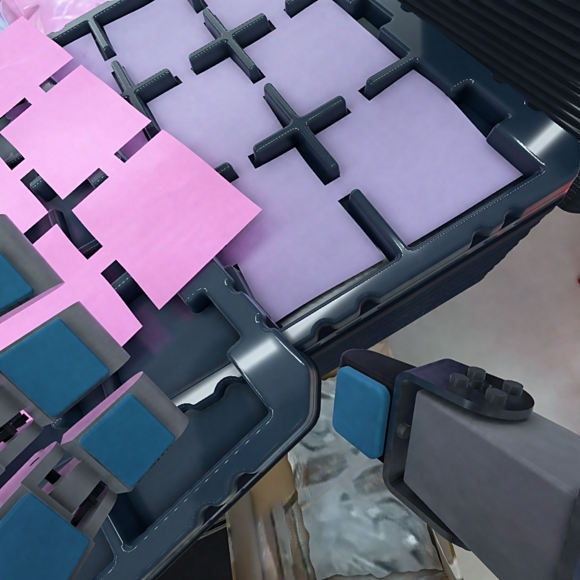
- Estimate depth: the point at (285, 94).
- 22.4 cm
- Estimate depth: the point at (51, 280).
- 9.8 cm
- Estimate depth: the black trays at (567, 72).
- 22.3 cm
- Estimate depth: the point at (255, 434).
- 14.2 cm
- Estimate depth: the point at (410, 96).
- 20.5 cm
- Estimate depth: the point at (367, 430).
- 9.0 cm
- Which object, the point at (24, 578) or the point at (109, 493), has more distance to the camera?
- The point at (109, 493)
